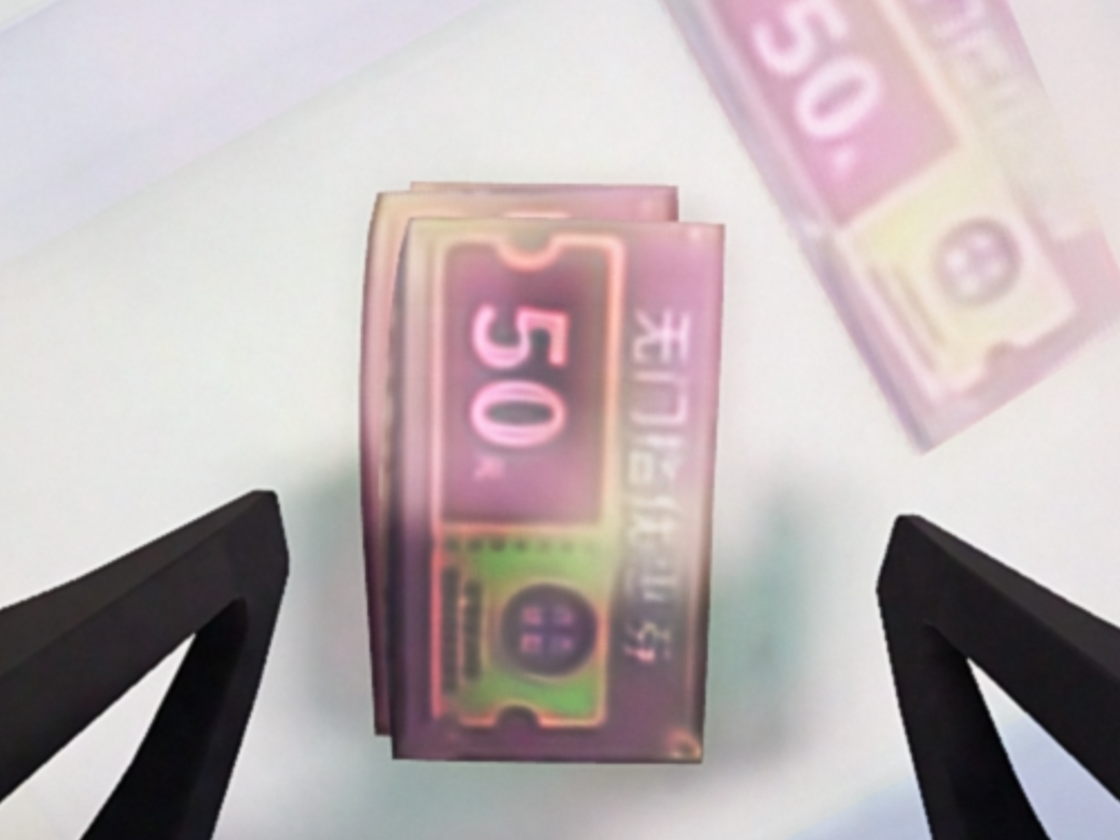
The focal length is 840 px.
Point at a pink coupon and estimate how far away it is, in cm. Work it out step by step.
Pixel: (823, 84)
Opposite edges: (782, 214), (1039, 74)
Apparent span = √((1039 − 782)² + (214 − 74)²) = 293 px
Actual span ≈ 6.8 cm
Depth = focal length × actual span / apparent span = 840 × 6.8 / 293 = 19.5 cm
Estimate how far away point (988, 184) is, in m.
0.198
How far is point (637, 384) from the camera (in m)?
0.192
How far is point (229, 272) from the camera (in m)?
0.196
